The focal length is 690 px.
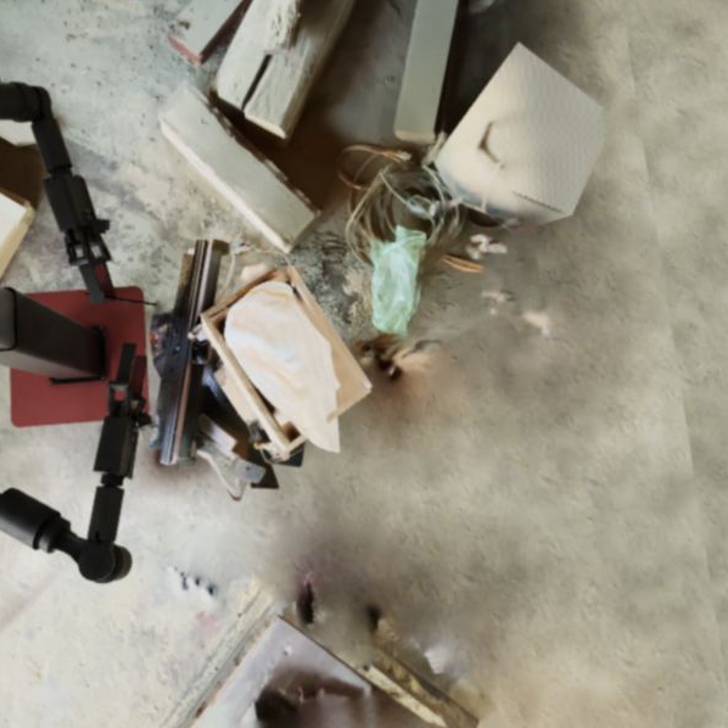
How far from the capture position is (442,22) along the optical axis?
256.9 centimetres

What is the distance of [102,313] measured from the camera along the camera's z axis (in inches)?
93.98

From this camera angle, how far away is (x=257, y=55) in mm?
2420

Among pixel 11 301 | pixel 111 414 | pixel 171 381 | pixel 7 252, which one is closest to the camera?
pixel 111 414

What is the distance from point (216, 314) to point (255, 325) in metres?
0.11

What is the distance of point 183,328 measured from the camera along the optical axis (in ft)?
4.52

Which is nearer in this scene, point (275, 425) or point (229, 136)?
point (275, 425)

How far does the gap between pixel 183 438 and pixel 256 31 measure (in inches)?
68.21

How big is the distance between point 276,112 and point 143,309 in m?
0.85

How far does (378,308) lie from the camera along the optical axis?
2.50 meters

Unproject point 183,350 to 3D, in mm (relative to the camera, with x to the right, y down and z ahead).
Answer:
(-365, -28, 1374)

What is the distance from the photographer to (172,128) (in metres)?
2.37

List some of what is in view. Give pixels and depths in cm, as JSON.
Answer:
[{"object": "grey-beige wood plank", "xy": [216, 155], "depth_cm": 237.4}, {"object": "grey block", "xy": [431, 84], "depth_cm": 253.9}, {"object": "pale peach irregular slab", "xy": [270, 357], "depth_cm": 111.1}]

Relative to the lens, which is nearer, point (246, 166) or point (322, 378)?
point (322, 378)

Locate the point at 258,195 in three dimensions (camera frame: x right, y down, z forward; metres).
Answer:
(-0.369, -0.590, 2.377)

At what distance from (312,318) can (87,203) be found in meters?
0.46

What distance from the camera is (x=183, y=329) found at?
1378 millimetres

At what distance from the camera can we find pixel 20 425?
2321 millimetres
